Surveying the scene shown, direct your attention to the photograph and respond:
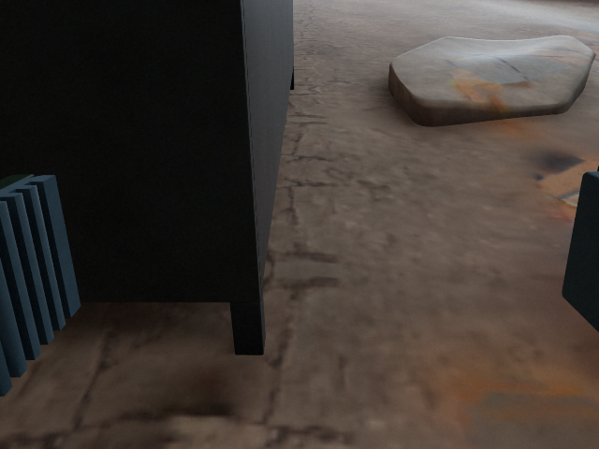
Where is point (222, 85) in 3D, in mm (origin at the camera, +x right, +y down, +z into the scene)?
(-79, -141, 505)

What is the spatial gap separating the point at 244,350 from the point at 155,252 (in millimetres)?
189

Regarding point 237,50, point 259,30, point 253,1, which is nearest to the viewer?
point 237,50

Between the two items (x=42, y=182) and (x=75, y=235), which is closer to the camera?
(x=42, y=182)

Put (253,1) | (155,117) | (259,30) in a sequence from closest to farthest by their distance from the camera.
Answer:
(155,117) → (253,1) → (259,30)

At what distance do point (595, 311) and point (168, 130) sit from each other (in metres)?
0.50

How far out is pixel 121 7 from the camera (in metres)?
0.47

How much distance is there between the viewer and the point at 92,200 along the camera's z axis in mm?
574

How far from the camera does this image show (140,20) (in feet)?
1.56

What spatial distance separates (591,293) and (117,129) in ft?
1.72

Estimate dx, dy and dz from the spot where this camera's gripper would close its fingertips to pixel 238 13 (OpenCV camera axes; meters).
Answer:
(-0.061, -0.203, 0.387)

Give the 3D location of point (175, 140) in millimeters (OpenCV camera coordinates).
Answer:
(-134, -90, 536)

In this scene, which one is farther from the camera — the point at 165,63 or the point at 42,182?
the point at 165,63

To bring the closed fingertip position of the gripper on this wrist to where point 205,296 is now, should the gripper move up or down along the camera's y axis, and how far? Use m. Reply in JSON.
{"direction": "down", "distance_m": 0.091}

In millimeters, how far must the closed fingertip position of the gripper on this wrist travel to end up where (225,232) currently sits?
517

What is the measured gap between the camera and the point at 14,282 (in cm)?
6.9

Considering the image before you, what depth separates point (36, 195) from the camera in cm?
7.5

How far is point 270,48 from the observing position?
31.43 inches

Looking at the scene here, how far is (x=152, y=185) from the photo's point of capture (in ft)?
1.85

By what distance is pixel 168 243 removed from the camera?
60.2cm

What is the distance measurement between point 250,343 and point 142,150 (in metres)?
0.30

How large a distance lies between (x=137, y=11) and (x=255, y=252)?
11.37 inches

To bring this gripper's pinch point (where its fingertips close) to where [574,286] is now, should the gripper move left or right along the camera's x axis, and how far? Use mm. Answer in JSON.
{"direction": "right", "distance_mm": 43}

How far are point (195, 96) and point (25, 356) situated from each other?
0.47 metres

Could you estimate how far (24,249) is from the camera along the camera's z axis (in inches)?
2.84

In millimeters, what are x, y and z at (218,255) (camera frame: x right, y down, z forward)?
(-99, 38, 609)

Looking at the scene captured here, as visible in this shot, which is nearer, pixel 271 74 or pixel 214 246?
pixel 214 246
